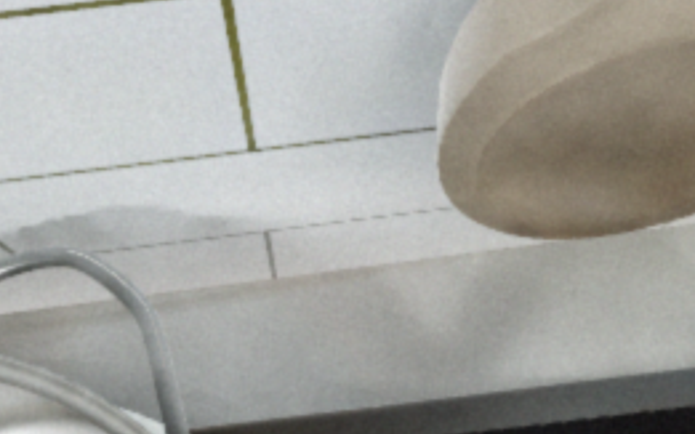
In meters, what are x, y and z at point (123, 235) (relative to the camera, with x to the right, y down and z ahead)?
(-0.043, 0.004, 0.137)

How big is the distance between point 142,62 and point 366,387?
10.9cm

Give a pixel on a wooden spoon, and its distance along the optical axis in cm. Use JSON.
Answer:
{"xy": [643, 43], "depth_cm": 5.5}

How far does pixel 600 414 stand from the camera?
0.170 m

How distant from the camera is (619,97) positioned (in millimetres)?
69

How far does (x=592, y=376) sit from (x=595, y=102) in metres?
0.124

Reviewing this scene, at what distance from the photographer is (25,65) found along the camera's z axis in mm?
83

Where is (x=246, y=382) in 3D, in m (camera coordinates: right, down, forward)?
(-0.025, 0.041, 0.172)

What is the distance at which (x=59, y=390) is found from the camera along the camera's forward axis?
92 mm

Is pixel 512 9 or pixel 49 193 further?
pixel 49 193

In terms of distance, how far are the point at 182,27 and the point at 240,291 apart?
0.105m

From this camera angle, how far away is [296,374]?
0.173 m

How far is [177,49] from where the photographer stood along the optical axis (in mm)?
85

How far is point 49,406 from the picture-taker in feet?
0.446

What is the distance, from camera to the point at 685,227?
0.627 feet
